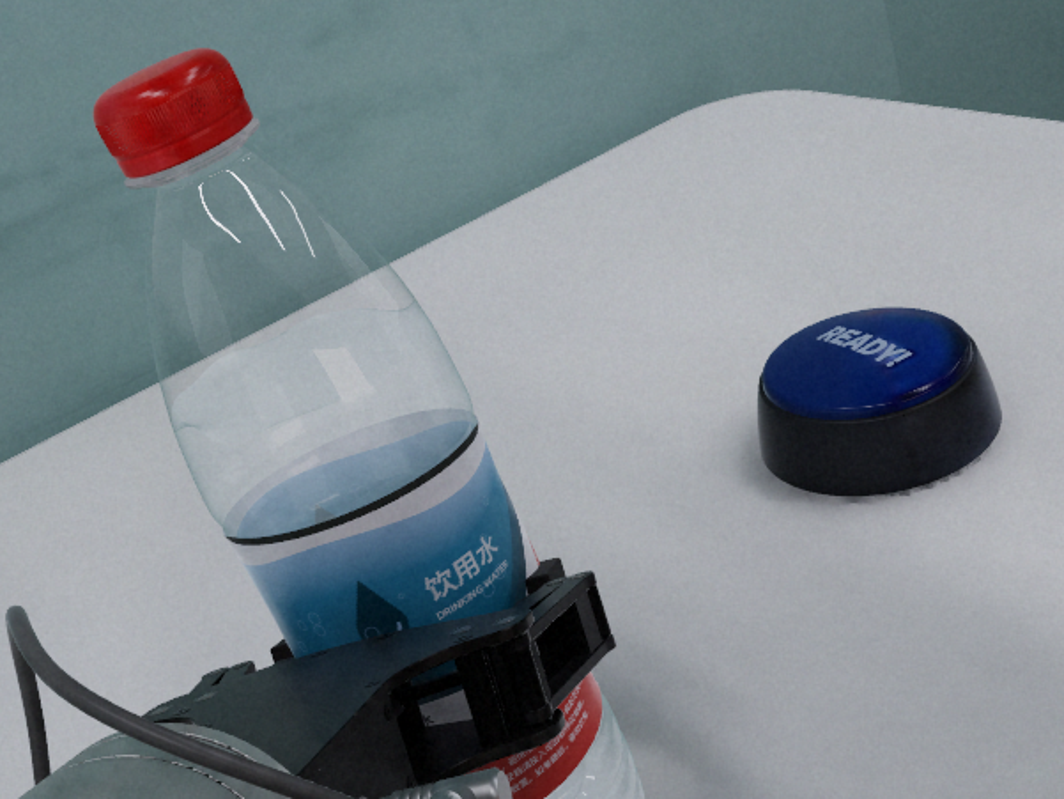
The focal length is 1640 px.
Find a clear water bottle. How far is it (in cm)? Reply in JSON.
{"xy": [314, 392], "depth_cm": 35.3}
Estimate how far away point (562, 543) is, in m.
0.59
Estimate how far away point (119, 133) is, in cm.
34.8
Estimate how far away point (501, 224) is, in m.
0.90
